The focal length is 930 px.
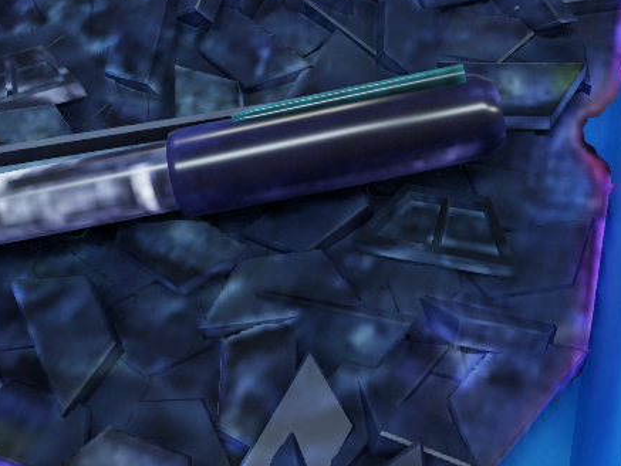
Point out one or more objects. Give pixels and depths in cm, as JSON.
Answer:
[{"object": "pen", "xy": [321, 155], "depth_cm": 13.5}]

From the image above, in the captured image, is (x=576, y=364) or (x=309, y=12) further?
(x=309, y=12)

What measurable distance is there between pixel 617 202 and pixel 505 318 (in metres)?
0.03

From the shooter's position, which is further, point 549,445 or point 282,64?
point 282,64

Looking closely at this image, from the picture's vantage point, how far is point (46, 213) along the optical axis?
0.463 feet

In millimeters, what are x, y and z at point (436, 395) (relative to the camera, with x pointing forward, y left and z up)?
(132, -18, -23)

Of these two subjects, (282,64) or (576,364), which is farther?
(282,64)

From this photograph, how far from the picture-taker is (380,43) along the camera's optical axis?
0.16 meters

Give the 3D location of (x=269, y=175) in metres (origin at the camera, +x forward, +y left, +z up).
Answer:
(0.137, 0.006, 0.009)

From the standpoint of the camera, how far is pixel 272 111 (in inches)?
5.43

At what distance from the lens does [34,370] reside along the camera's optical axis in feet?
0.47

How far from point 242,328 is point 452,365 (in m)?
0.03

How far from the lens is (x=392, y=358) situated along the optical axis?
13.4 centimetres

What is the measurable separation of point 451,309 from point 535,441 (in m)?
0.02

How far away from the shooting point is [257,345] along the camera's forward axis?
0.447 feet

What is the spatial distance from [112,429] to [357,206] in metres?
0.05

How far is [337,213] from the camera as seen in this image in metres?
0.14

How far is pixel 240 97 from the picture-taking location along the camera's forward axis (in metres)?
0.16
